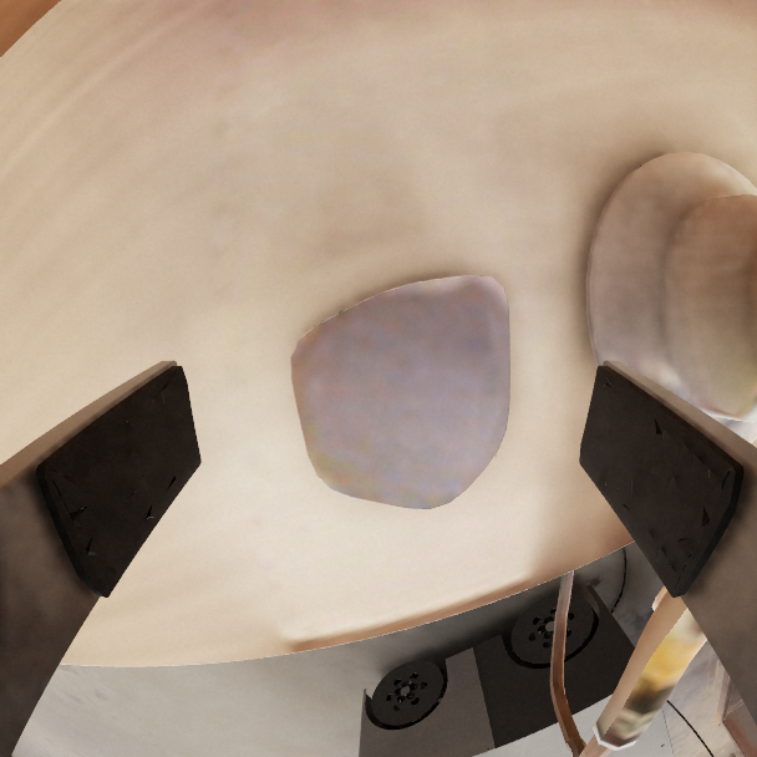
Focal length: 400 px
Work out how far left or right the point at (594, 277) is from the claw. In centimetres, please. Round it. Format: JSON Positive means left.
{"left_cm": -6}
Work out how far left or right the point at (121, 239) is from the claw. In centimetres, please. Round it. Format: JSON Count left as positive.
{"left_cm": 10}
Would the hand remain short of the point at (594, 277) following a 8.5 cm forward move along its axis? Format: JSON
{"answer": false}
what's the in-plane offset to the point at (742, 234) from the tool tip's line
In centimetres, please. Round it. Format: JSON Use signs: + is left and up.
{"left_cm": -10, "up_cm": 5}
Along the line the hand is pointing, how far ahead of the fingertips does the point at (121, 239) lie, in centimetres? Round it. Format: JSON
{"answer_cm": 5}
